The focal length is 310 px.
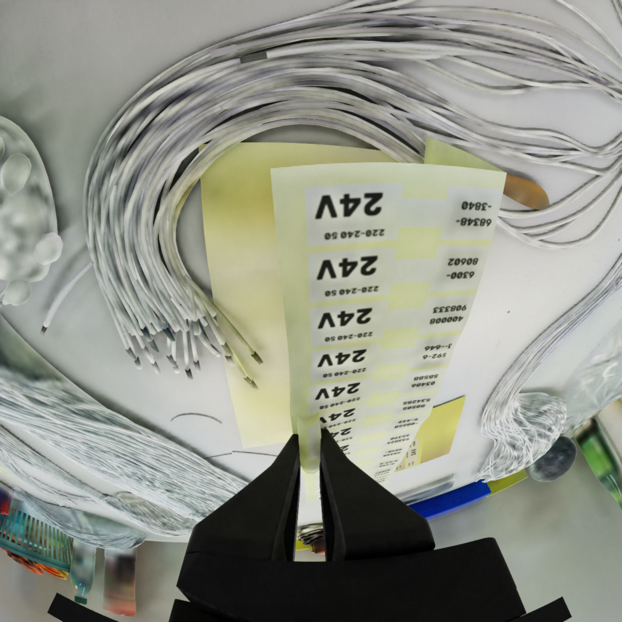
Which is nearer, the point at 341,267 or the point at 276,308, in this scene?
the point at 341,267

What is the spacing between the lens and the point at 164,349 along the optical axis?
16.7 cm

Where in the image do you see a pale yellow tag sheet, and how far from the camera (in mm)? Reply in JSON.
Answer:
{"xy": [344, 276], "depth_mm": 80}

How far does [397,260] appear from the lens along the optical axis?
0.257ft

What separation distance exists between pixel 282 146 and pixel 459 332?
0.095 meters

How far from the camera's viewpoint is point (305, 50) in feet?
0.258

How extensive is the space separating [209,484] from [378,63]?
34.7 centimetres

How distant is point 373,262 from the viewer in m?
0.078

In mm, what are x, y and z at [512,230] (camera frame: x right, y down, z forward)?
(114, -46, 145)

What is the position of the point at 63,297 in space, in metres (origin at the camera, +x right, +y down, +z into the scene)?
(-0.118, -0.007, 0.115)

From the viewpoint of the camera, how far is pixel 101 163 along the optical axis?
0.301 ft

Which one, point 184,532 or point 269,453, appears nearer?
point 269,453

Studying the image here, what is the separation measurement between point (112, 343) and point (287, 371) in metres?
0.109

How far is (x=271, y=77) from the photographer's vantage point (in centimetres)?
8.5

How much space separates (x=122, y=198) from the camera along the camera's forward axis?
0.101 meters

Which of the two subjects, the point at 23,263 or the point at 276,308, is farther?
the point at 276,308

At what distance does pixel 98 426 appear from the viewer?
174 millimetres

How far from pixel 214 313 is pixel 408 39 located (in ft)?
0.508
